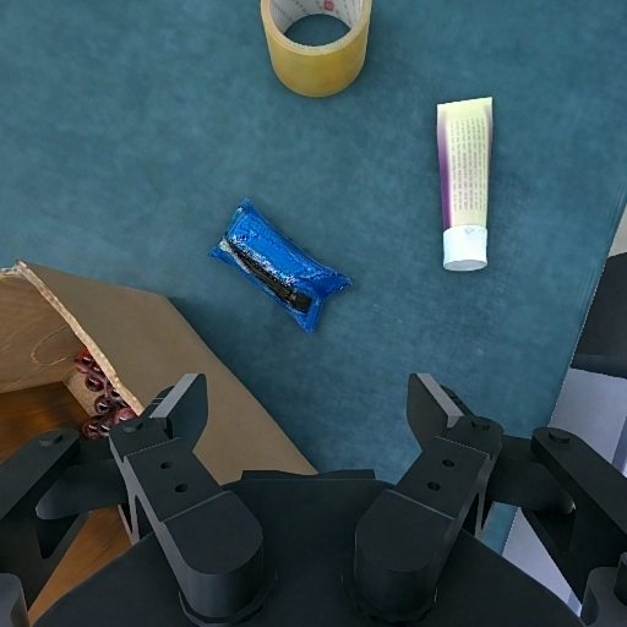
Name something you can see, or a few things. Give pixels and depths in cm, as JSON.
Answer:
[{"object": "blue snack packet", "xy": [319, 282], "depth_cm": 31.3}, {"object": "yellow tape", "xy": [306, 70], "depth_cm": 31.1}]

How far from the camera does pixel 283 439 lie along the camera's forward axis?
312 millimetres

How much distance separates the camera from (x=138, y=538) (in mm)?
81

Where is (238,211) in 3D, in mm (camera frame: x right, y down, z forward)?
(-66, -90, 319)

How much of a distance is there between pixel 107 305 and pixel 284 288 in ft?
0.427

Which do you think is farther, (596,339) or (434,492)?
(596,339)

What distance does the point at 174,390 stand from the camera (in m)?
0.126

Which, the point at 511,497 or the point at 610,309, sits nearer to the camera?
the point at 511,497

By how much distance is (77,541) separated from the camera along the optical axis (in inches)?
9.51

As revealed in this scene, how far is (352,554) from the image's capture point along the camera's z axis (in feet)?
0.202

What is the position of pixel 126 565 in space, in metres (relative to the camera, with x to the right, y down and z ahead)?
(-0.031, 0.042, 0.061)

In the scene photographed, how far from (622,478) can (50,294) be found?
224 millimetres

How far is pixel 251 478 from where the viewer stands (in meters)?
0.083

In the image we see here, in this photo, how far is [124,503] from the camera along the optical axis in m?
0.099

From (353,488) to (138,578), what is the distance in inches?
1.66

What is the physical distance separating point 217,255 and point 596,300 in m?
0.482

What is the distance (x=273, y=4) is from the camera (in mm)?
310

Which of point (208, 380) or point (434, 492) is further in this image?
point (208, 380)
